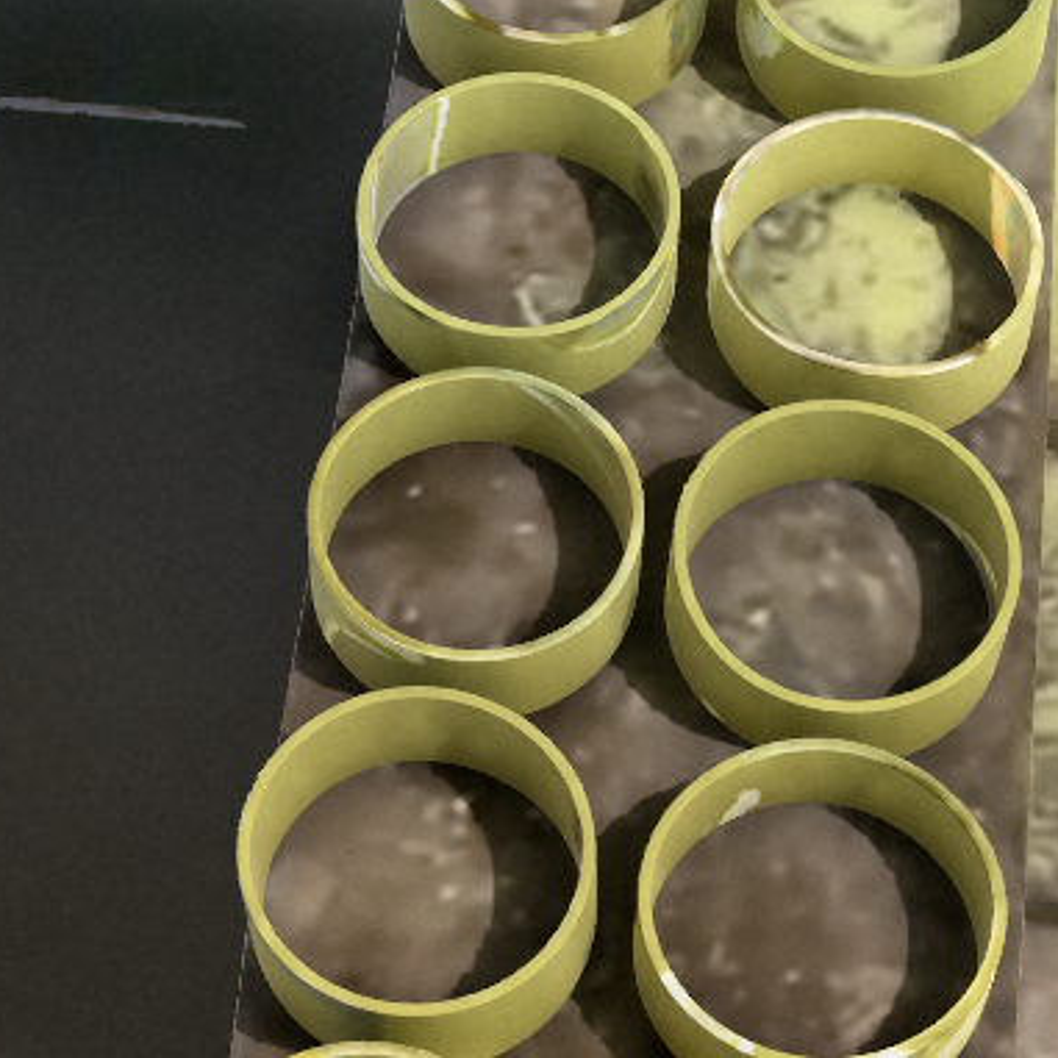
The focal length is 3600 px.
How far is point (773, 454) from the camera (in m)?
0.556
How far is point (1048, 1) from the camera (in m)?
0.584
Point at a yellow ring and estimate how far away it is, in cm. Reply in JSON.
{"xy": [926, 159], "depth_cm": 58.3}
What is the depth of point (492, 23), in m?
0.587
